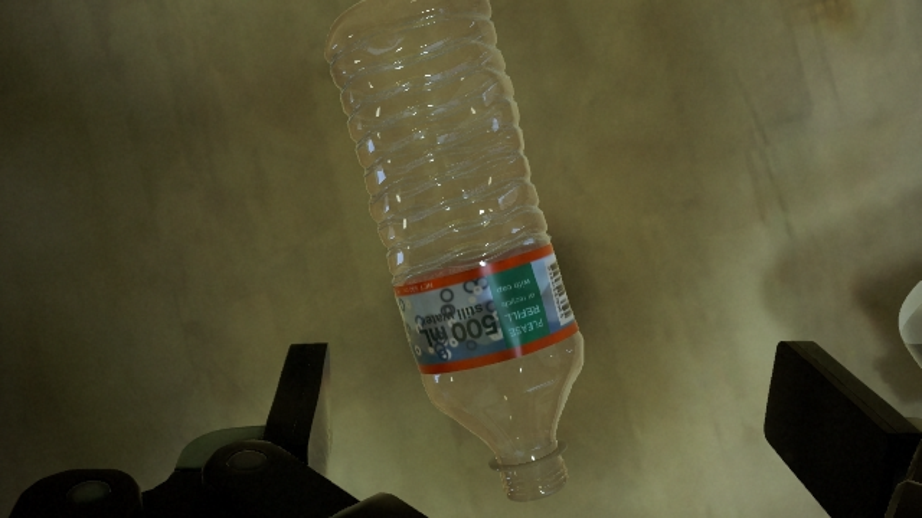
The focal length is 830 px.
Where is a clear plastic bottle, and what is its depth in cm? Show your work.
Pixel: (513, 353)
Edge pixels: (389, 267), (545, 223)
Size in pixels = √((545 - 389)² + (267 - 223)²) = 162 px
Physical size ≈ 6.0 cm
Distance from the camera = focal length · physical size / size in pixels = 830 · 6.0 / 162 = 30.7 cm
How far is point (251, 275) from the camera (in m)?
0.384
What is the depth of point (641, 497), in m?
0.344
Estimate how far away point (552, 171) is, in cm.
34.1
